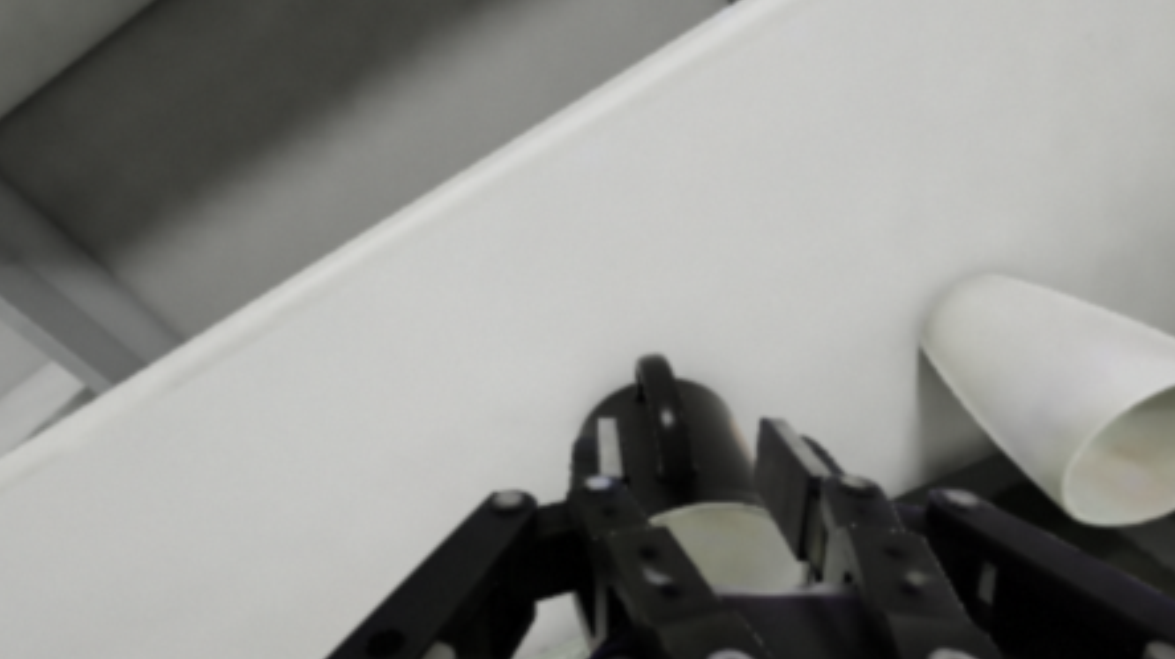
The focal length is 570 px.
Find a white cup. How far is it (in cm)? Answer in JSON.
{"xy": [1107, 398], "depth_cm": 19.1}
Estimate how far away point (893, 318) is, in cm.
28.4
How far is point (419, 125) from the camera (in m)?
0.398
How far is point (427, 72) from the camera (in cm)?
38.3
